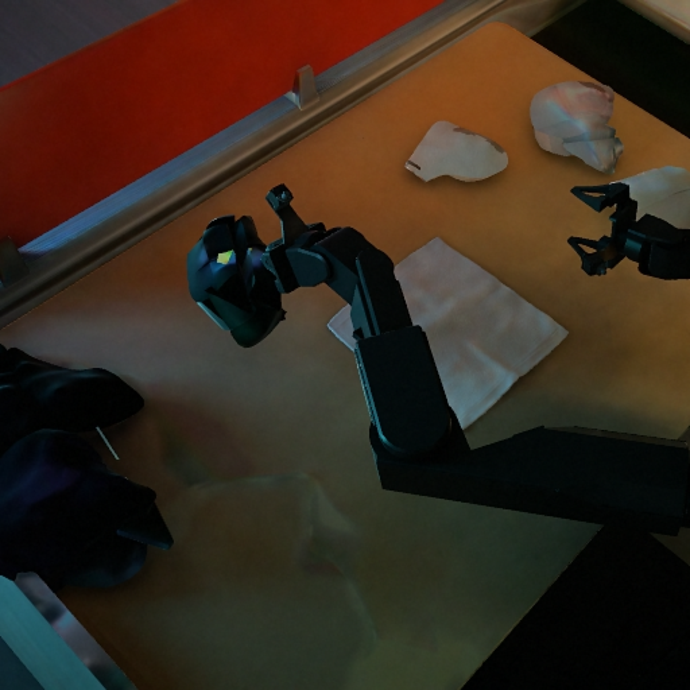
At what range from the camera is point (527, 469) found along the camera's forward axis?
101.7 cm

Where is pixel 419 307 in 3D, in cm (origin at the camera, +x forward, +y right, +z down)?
(167.6, 13.0, -6.4)

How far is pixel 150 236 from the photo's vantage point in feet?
5.649

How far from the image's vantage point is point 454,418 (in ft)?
3.496

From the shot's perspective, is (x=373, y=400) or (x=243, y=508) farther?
(x=243, y=508)

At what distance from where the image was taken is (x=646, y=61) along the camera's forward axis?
238.0 centimetres

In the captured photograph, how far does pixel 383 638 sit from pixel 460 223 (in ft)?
2.668

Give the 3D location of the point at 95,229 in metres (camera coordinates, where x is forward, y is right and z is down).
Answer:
(1.651, -0.428, -0.197)

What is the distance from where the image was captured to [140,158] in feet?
5.451

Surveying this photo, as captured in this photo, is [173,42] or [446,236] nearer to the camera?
[173,42]

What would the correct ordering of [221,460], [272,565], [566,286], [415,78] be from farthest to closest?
[415,78] → [566,286] → [221,460] → [272,565]

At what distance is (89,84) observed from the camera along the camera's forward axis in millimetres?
1463

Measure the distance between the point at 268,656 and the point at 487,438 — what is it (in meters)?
0.487

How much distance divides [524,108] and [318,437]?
92.6cm

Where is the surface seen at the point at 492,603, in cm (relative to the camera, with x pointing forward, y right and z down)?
(137.3, 21.0, 36.7)

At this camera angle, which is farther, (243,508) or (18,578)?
(243,508)

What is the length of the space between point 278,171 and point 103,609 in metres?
0.897

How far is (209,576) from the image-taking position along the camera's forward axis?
4.456 ft

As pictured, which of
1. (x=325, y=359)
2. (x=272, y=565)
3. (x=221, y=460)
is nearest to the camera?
(x=272, y=565)

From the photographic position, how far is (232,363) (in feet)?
5.171

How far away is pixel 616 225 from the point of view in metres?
1.515

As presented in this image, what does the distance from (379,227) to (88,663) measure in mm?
930

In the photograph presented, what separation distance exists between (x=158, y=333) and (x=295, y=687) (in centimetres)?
62.1
